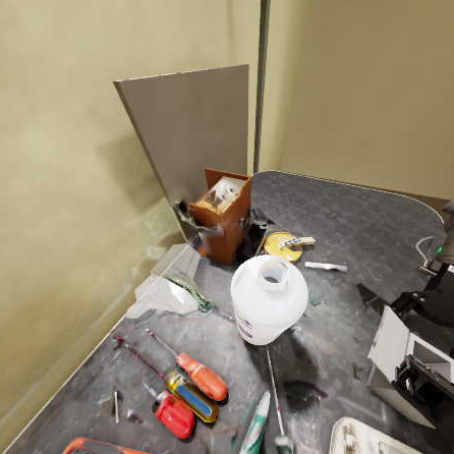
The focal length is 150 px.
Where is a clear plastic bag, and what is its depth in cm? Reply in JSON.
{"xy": [177, 270], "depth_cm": 33.7}
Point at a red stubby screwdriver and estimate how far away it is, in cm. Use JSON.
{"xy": [174, 418], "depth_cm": 21.8}
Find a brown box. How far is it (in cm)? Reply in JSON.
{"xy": [225, 236], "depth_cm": 31.4}
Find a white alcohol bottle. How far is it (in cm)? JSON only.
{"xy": [265, 283], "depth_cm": 14.6}
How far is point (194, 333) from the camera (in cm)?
30.8
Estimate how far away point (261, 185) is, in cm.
64.8
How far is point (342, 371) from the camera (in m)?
0.266
